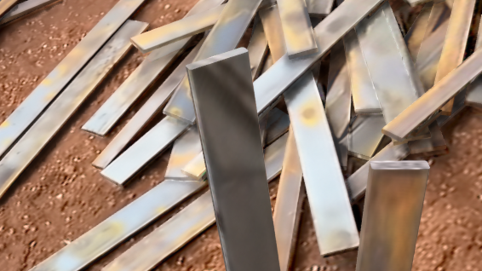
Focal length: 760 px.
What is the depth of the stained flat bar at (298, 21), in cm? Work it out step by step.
Real size ≈ 2.9 cm
Endpoints: (282, 25), (309, 19)
Apparent size = sqrt((309 - 282)^2 + (25 - 19)^2) = 28 px
Depth = focal length * real size / apparent size = 760 * 2.9 / 28 = 78.7 cm
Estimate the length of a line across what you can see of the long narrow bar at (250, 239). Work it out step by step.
Real size ≈ 2.1 cm
Endpoints: (220, 244), (275, 236)
Apparent size = sqrt((275 - 220)^2 + (244 - 236)^2) = 56 px
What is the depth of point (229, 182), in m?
0.260
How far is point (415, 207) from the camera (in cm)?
28.7
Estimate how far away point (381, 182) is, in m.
0.283
